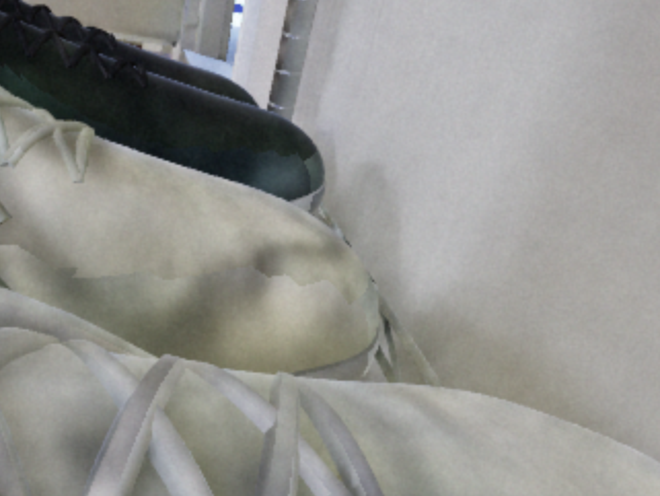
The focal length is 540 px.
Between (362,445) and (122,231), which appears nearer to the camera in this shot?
(362,445)

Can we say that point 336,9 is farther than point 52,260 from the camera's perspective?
Yes

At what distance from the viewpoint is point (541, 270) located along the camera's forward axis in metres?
0.213

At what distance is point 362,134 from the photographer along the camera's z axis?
1.171 feet

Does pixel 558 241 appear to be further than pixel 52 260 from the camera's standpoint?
Yes

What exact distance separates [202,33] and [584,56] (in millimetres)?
1502

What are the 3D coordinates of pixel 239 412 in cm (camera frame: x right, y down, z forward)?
(-1.1, 2.0, 6.3)

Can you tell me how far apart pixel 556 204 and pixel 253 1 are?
532 millimetres

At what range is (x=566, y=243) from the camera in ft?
0.672

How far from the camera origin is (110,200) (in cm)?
13.0

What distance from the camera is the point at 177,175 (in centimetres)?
15.4

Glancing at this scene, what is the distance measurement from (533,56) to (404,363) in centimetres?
14.6

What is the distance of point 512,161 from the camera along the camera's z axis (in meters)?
0.233

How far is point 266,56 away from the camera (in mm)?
598

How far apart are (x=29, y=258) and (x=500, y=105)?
195 mm

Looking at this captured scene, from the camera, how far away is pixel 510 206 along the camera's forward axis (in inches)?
9.08

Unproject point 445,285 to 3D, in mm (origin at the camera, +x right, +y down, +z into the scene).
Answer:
(48, 18, 262)
